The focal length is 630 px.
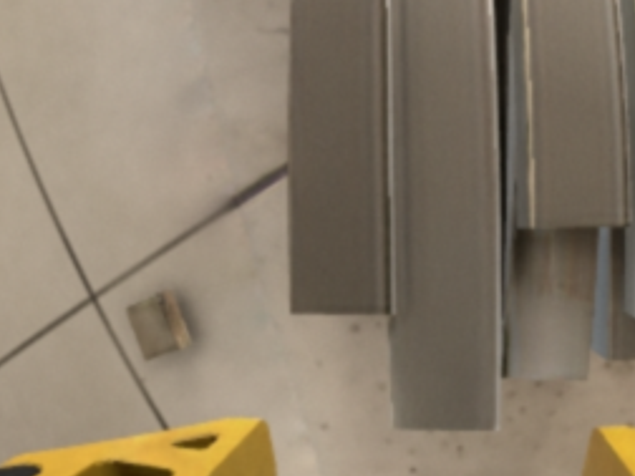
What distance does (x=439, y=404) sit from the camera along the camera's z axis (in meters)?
0.128

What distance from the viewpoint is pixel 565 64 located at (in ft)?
0.391

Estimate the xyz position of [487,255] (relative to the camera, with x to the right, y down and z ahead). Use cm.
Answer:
(3.5, 0.4, 12.5)

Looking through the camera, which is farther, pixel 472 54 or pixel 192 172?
pixel 192 172

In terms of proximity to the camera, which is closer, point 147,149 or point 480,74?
point 480,74

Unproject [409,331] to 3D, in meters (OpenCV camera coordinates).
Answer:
(0.019, 0.020, 0.129)

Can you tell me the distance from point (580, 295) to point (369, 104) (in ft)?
0.227

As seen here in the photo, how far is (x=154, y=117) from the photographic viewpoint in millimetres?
261

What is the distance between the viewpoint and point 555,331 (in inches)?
5.64

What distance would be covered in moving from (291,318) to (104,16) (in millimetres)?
161

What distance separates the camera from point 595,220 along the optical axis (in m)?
0.119

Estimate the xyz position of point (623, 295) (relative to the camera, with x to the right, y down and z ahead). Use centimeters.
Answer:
(7.4, 1.5, 13.9)

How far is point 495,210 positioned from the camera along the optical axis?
0.408 ft

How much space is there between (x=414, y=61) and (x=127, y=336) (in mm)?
191

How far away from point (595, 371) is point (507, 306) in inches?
4.28

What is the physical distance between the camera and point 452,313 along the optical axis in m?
0.127

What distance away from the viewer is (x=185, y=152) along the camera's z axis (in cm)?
25.9

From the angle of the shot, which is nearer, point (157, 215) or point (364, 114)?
point (364, 114)

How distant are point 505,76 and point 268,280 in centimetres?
13.7

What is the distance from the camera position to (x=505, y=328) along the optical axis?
0.146 m

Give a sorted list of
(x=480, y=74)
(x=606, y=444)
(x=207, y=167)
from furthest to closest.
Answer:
1. (x=207, y=167)
2. (x=480, y=74)
3. (x=606, y=444)

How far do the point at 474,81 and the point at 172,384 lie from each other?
7.58 inches

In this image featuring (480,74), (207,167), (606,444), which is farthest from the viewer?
(207,167)
